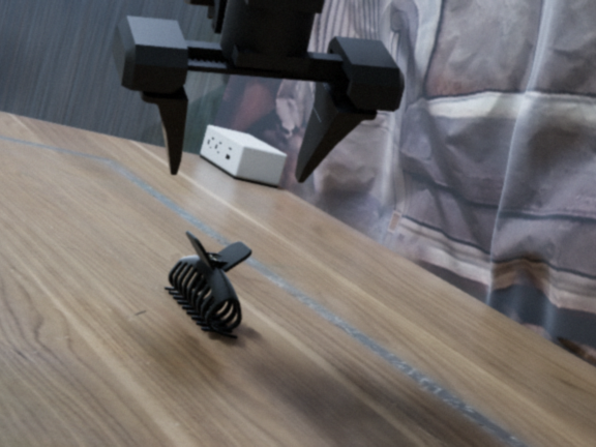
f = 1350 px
* **farther from viewpoint the white box located at (x=215, y=150) vs the black hair clip located at (x=215, y=280):** white box
* **larger camera distance pixel (x=119, y=231) or pixel (x=386, y=385):** pixel (x=119, y=231)
* **range to pixel (x=170, y=353) (inches):** 33.2
